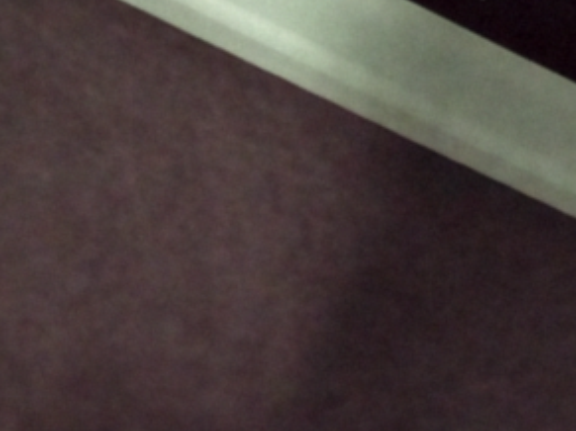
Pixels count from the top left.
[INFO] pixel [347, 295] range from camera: 0.25 m
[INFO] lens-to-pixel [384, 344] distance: 0.26 m
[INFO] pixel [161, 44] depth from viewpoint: 0.25 m
